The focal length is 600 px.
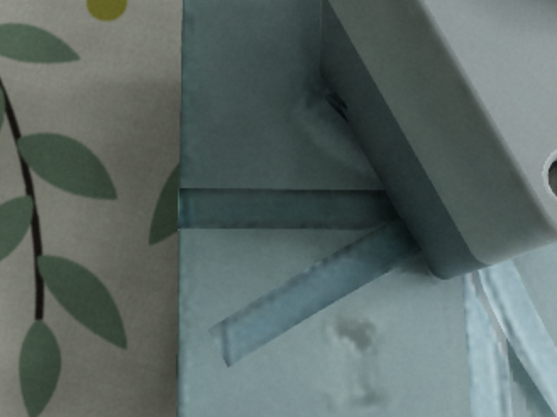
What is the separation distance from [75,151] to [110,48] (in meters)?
0.043

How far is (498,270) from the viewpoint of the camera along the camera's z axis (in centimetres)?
15.1

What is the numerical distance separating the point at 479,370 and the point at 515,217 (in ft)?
0.233

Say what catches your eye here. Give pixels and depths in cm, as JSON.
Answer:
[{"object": "gift box lid", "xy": [275, 346], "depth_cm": 14.9}]

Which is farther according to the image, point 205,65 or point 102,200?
point 102,200

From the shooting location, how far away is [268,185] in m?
0.159

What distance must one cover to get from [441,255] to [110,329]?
0.139m

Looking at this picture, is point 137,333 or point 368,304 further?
point 137,333

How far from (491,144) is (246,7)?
0.102 metres

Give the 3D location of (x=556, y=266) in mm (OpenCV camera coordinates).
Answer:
(73, 15, 152)

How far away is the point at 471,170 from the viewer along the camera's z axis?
3.82 inches

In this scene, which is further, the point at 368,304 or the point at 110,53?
the point at 110,53

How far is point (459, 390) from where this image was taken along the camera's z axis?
14.5 cm

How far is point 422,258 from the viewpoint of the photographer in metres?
0.153

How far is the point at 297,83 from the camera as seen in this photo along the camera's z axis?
16.5 cm

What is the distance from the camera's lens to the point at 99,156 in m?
0.240

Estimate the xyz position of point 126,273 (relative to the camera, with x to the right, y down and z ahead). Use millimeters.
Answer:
(-58, 25, 230)

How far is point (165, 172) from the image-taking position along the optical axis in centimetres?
23.8
